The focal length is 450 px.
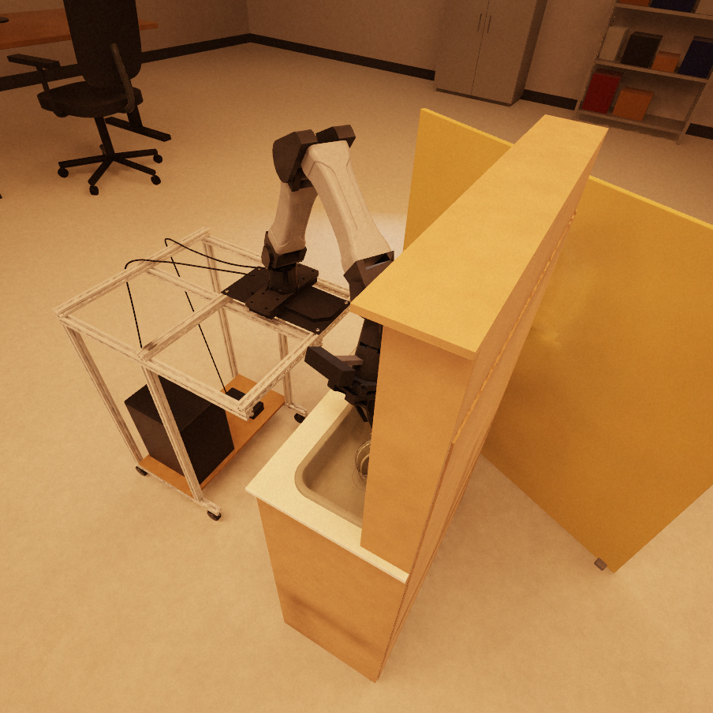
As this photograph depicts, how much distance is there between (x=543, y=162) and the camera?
0.607m

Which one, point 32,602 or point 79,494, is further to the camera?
point 79,494

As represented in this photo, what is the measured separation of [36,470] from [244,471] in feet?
2.148

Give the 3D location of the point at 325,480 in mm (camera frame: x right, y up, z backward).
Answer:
(-54, -220, -800)

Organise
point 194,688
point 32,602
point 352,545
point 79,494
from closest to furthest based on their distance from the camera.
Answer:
1. point 352,545
2. point 194,688
3. point 32,602
4. point 79,494

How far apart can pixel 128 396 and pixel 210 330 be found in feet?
1.477

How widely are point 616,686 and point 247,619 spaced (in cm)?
95.5

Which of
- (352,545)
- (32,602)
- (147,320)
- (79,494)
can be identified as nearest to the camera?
(352,545)

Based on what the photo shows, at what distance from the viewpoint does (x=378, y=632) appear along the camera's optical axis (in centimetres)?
84.3

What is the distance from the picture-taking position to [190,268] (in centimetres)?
236.8

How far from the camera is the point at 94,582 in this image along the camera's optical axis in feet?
4.091

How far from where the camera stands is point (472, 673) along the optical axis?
3.639ft

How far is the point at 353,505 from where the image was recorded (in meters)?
0.769

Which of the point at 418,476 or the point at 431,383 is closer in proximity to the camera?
the point at 431,383

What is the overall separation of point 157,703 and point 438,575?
0.755m

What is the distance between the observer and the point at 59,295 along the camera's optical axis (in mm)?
2160

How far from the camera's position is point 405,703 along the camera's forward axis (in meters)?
1.061

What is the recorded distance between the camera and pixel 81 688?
107.3 centimetres

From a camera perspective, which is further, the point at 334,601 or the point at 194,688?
the point at 194,688

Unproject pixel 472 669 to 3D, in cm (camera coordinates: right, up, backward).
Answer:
(29.5, -79.2, -111.5)

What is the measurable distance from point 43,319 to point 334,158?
190.1 centimetres

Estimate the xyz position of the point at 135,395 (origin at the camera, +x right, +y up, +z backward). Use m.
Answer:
(-0.607, -0.109, -1.279)

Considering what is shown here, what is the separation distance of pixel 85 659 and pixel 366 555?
36.97 inches
